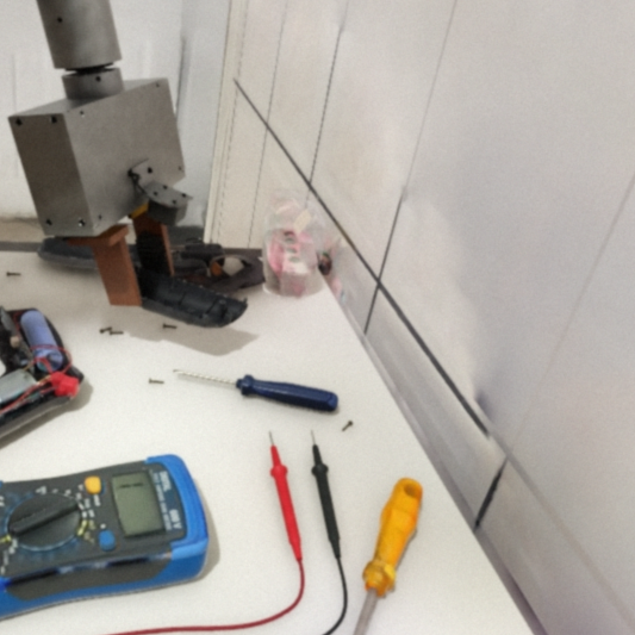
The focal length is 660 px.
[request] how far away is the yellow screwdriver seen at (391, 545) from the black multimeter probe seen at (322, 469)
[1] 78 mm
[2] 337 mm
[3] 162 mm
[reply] [1] 78 mm
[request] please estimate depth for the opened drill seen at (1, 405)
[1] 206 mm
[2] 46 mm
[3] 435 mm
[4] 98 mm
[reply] [3] 435 mm
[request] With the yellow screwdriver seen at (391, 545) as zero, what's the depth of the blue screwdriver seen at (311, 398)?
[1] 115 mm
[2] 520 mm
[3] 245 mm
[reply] [1] 115 mm
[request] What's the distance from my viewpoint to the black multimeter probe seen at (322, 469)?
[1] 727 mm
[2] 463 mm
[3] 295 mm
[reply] [2] 463 mm
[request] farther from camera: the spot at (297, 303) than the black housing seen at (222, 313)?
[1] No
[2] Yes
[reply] [2] Yes
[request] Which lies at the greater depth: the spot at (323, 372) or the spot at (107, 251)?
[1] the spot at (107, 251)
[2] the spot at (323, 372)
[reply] [2] the spot at (323, 372)
